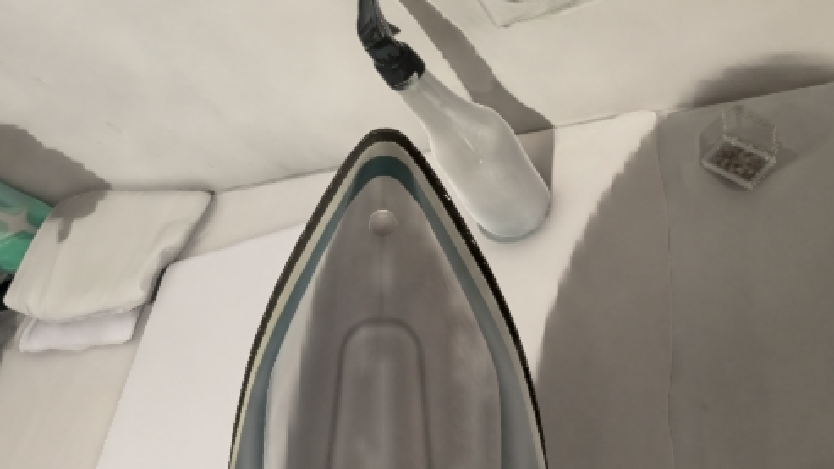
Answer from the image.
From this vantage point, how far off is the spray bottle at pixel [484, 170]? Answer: 48.4 centimetres
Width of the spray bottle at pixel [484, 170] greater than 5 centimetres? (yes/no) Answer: Yes
